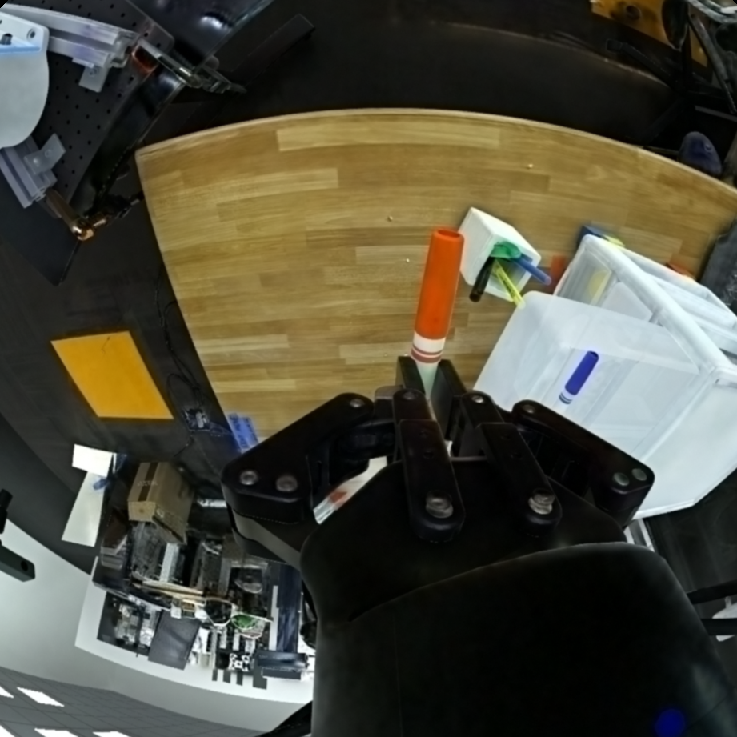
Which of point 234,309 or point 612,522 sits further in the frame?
point 234,309

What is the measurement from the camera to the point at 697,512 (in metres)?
0.925

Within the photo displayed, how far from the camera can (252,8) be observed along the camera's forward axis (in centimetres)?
23.3

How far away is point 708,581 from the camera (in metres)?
0.780

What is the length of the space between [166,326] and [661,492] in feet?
5.583

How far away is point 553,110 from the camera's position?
0.864m

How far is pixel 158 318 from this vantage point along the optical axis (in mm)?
1382

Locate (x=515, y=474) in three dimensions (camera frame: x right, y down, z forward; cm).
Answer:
(3.7, 2.6, 8.3)

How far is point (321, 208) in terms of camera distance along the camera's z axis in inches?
16.32

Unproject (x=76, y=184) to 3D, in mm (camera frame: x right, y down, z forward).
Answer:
(-399, -255, 335)

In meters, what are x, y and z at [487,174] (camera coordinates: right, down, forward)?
(0.146, -0.240, 0.383)

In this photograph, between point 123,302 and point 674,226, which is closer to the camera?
point 674,226

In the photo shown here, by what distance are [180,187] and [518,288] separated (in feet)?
1.428

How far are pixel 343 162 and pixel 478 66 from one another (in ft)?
2.876

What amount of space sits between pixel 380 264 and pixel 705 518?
151.7 centimetres

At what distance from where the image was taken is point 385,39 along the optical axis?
74.8cm

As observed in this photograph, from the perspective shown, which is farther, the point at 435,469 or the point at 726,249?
the point at 726,249

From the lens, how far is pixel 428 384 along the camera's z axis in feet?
0.553

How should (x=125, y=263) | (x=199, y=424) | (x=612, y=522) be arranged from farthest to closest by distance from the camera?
(x=199, y=424)
(x=125, y=263)
(x=612, y=522)

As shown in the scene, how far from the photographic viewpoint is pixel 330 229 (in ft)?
1.424

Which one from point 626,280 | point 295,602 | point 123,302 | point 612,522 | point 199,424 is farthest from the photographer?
point 199,424

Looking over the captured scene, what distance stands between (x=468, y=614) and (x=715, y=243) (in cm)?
72.2

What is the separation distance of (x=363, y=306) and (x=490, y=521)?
0.456 meters
